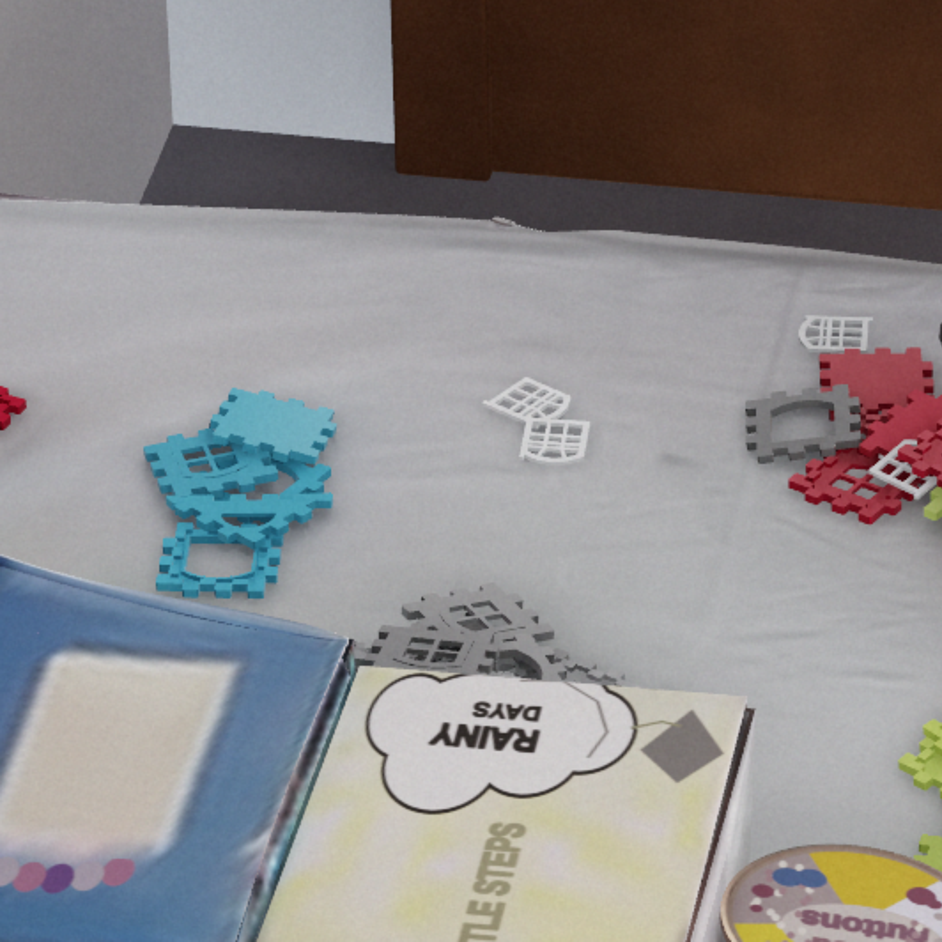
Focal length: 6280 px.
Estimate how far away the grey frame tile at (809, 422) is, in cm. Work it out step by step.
Physical size ~ 5.3 cm
Edge pixels: (747, 430), (860, 417)
Size in pixels = sqrt((860 - 747)**2 + (430 - 417)**2) = 114 px
Distance = focal length * physical size / size in pixels = 6280 * 5.3 / 114 = 292.0 cm
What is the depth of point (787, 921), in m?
2.505
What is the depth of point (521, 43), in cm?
449.3
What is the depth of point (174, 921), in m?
2.420
